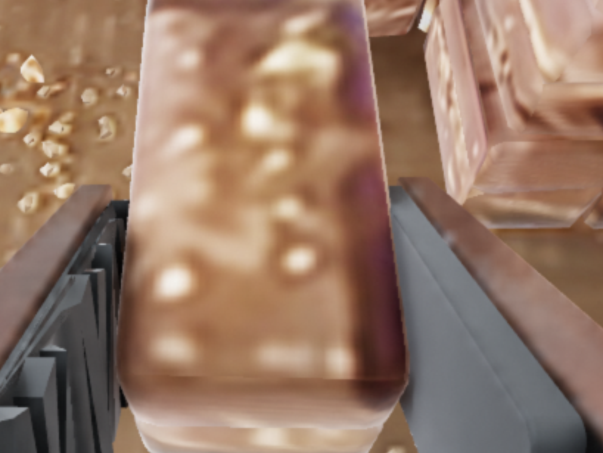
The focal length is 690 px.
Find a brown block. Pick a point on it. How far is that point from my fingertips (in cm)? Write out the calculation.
Where the fingertips would meet: pixel (256, 260), depth ≈ 8.6 cm
Brown block: pixel (226, 226), depth ≈ 7.2 cm
Ahead = object depth - fingertip depth = 7.2 - 8.6 = -1.4 cm
Right of the fingertips ≈ -0.3 cm
Down from the fingertips ≈ -0.5 cm
Distance = √(ahead² + right² + down²) = √((-1.4)² + (-0.3)² + (-0.5)²) = 1.5 cm
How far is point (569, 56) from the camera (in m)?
0.114
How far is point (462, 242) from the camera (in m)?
0.063
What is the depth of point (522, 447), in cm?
4.0
